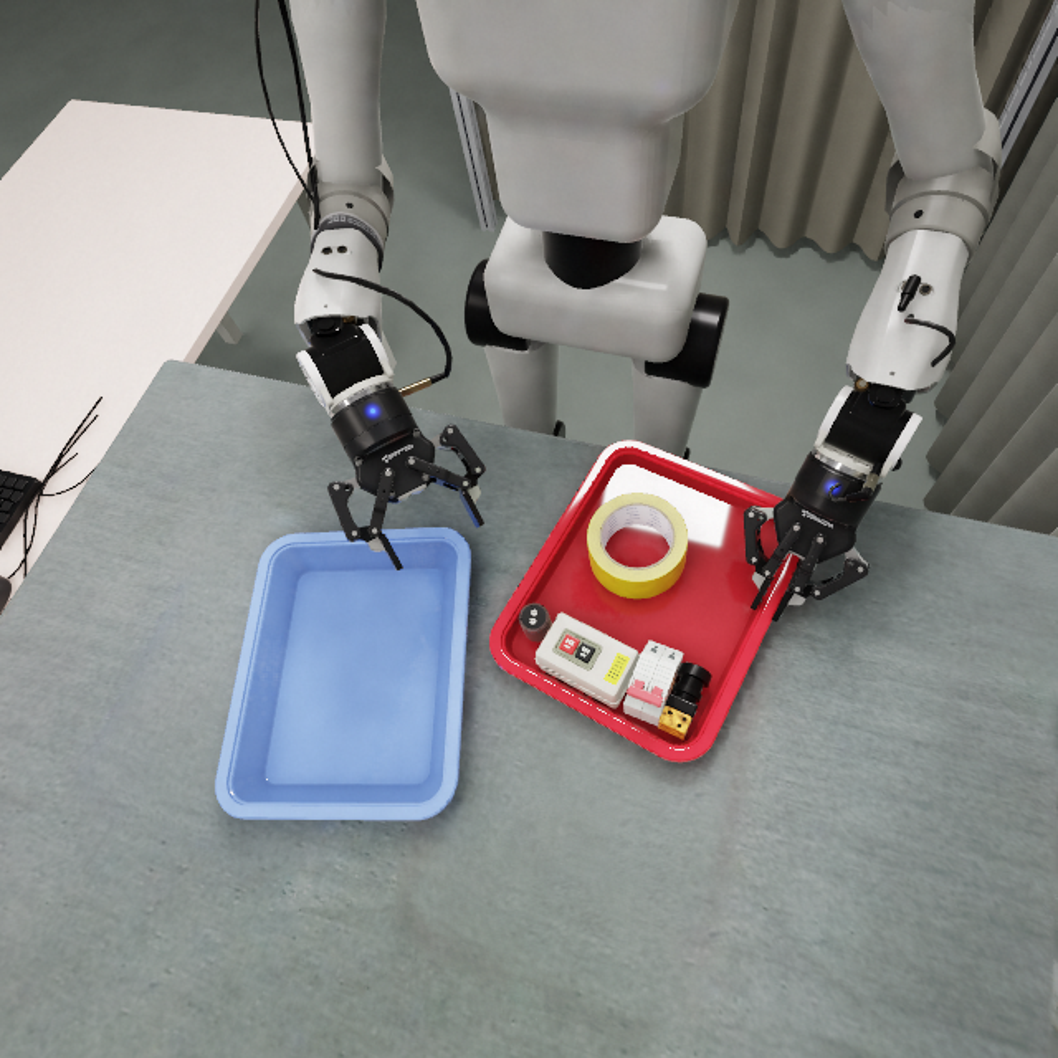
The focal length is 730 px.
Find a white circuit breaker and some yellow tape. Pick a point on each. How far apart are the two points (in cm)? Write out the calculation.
White circuit breaker: at (642, 690), depth ≈ 71.4 cm
Yellow tape: at (600, 528), depth ≈ 81.5 cm
Difference across the image ≈ 16.1 cm
Depth difference = 81.5 - 71.4 = 10.1 cm
Total distance = sqrt(difference across the image^2 + depth difference^2) = sqrt(16.1^2 + 10.1^2) = 19.0 cm
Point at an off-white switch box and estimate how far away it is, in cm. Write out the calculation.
Pixel: (587, 670)
Edge pixels: (573, 685), (601, 633)
Apparent span = sqrt((601 - 573)^2 + (685 - 633)^2) = 59 px
Physical span ≈ 6.2 cm
Distance from the camera = focal length * physical span / apparent span = 730 * 6.2 / 59 = 76.7 cm
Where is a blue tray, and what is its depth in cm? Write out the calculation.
Pixel: (362, 739)
Edge pixels: (238, 667), (464, 680)
Apparent span = sqrt((464 - 238)^2 + (680 - 667)^2) = 226 px
Physical span ≈ 25.6 cm
Distance from the camera = focal length * physical span / apparent span = 730 * 25.6 / 226 = 82.7 cm
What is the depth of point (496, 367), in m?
1.110
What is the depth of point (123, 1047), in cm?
69.4
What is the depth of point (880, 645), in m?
0.772
